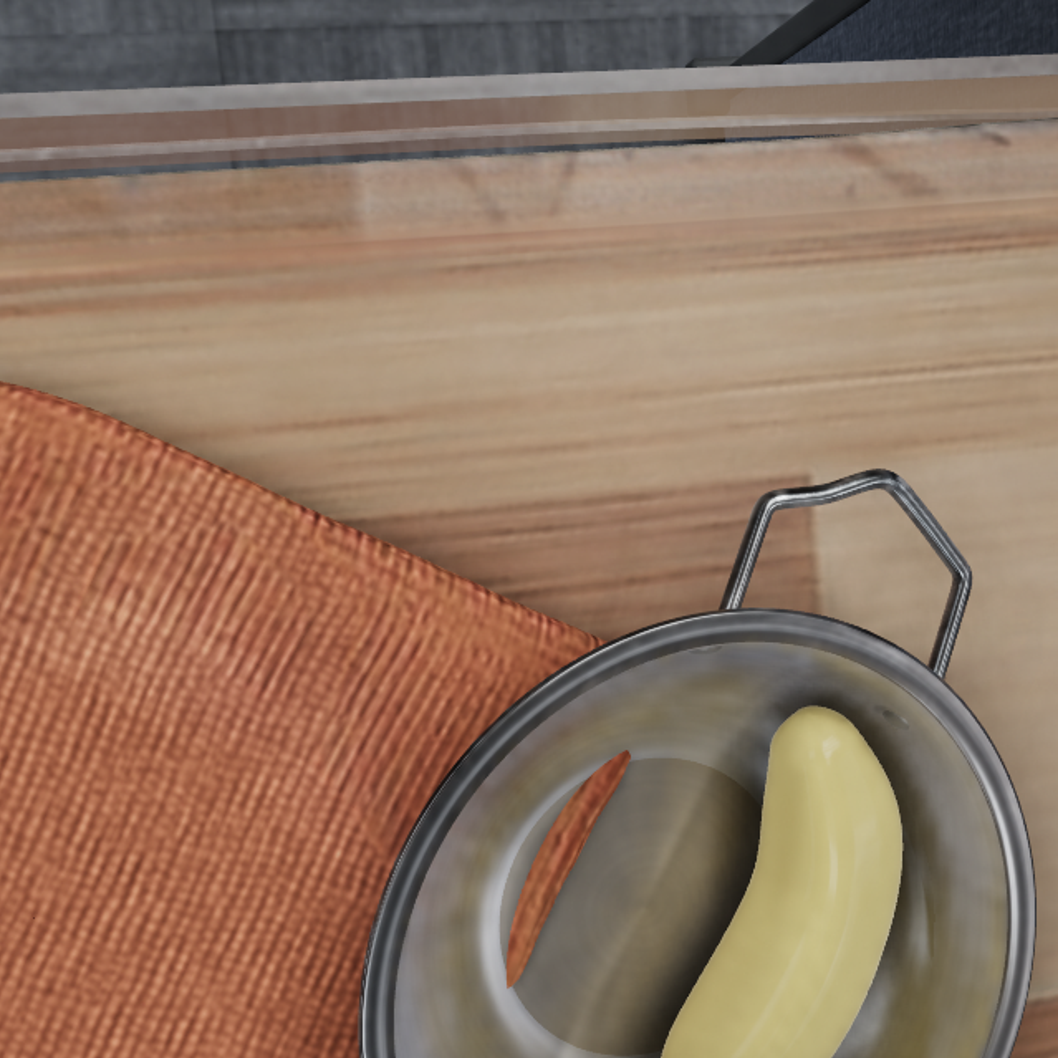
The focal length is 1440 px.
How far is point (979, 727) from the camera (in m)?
0.196
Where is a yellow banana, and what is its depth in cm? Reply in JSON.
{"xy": [845, 828], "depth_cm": 19.9}
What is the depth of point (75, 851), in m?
0.195
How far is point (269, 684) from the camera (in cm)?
19.7
